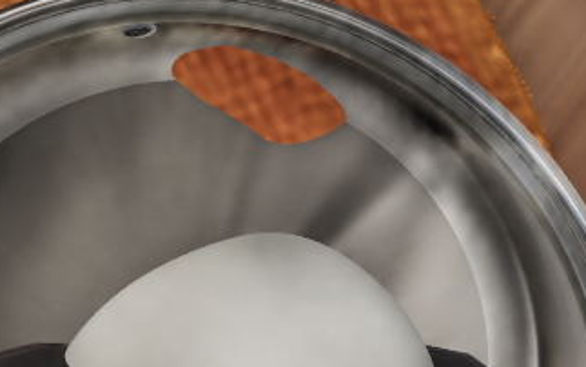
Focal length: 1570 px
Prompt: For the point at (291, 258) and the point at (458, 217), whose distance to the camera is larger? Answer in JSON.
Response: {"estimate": "point at (458, 217)"}

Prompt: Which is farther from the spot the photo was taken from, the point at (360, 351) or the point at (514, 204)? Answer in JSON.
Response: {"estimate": "point at (514, 204)"}

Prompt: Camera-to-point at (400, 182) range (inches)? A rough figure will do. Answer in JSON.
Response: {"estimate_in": 8}

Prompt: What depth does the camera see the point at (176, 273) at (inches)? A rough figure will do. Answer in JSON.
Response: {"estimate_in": 7}

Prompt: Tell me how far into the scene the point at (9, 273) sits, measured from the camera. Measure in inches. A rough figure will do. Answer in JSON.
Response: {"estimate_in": 7}

